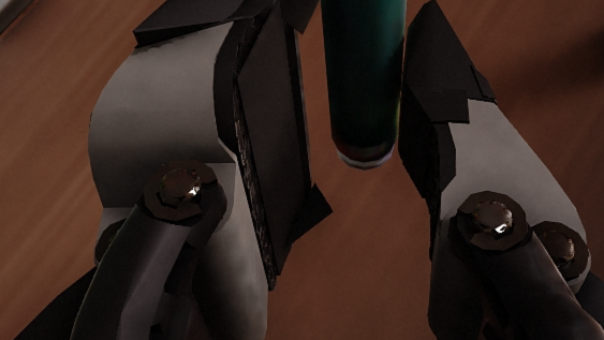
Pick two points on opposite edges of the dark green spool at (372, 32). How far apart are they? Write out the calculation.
Actual span ≈ 1.5 cm
Endpoints: (323, 32), (404, 32)
Apparent span = 404 − 323 = 81 px
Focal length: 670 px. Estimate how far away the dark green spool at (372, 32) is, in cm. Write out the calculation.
Depth = focal length × actual span / apparent span = 670 × 1.5 / 81 = 12.4 cm
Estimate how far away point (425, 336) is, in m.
0.183
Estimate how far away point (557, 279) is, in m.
0.079
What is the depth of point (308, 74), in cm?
21.9
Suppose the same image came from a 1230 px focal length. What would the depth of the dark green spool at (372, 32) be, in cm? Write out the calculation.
Depth = focal length × actual span / apparent span = 1230 × 1.5 / 81 = 22.8 cm
